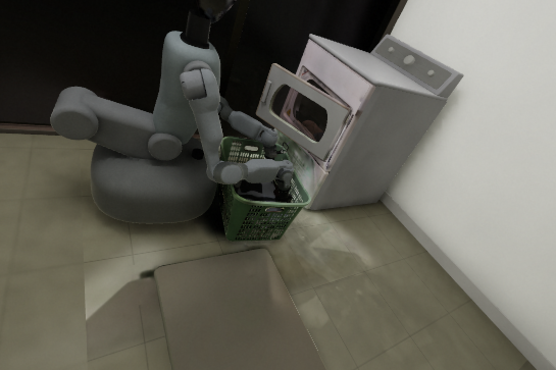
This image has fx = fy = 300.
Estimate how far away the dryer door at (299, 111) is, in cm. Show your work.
Physical size ≈ 35.8 cm
Edges: (285, 135), (314, 86)
Size in the image = sqrt((314 - 285)^2 + (135 - 86)^2) = 57 px
Depth = focal length * physical size / size in the image = 300 * 35.8 / 57 = 188.4 cm
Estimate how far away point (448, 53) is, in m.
1.991
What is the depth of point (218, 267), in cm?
137.0
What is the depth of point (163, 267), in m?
1.271
